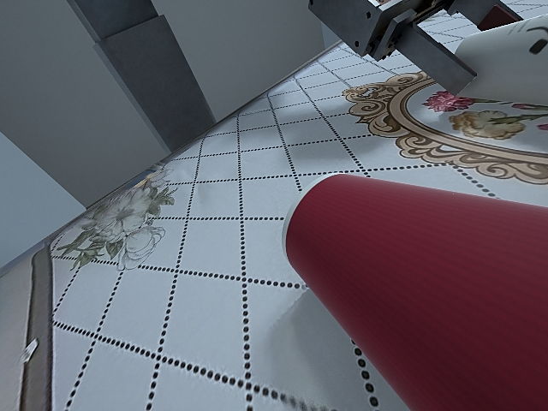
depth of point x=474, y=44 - 21.3 cm
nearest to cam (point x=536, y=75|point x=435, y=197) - point x=435, y=197
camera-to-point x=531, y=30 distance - 18.2 cm
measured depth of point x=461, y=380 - 5.5 cm
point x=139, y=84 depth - 52.0 cm
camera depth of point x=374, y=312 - 7.7 cm
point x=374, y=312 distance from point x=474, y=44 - 25.8 cm
